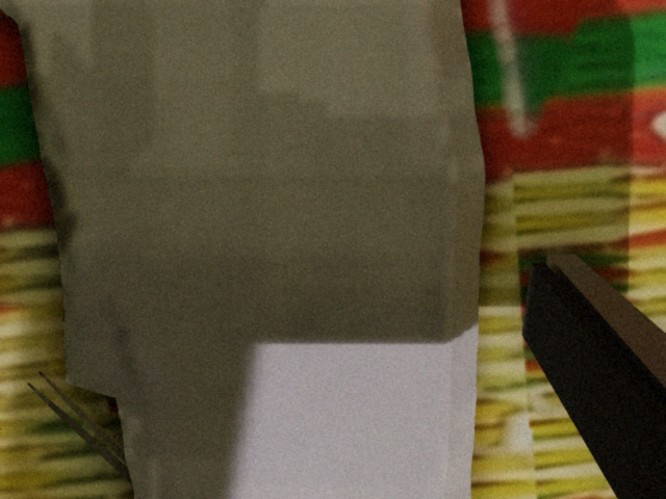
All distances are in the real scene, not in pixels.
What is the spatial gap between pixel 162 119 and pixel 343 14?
3.3 cm

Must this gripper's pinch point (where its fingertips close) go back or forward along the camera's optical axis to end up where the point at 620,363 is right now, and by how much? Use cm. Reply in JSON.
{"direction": "back", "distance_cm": 2.8}

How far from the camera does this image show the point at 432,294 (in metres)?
0.096

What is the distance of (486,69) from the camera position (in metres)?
0.101

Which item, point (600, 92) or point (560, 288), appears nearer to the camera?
point (560, 288)

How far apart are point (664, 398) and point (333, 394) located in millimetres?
52

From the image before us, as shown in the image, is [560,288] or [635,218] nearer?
[560,288]

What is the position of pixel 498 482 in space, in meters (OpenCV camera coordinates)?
(0.031, 0.043, 0.110)

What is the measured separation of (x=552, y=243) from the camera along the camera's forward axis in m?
0.104

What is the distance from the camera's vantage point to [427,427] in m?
0.098

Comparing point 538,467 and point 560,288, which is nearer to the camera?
point 560,288

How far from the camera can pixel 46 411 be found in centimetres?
10.9

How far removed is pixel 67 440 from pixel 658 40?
12.6 cm

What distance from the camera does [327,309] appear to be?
96mm

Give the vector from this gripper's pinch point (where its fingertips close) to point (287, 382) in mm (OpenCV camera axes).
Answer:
(4, 14, 8)

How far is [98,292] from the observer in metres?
0.096

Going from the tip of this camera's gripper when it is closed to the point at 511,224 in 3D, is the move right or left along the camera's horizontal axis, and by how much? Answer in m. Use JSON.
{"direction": "right", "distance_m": 0.043}

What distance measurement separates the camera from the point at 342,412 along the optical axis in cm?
9.8

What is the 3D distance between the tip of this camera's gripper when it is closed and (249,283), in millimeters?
7

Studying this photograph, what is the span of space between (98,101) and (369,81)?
0.043m

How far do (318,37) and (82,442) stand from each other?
8.3 centimetres

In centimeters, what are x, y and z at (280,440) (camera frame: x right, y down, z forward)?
(-0.9, 3.1, 9.8)

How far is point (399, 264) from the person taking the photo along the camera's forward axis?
0.314 feet

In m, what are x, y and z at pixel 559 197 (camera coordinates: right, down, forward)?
(0.039, -0.009, 0.103)
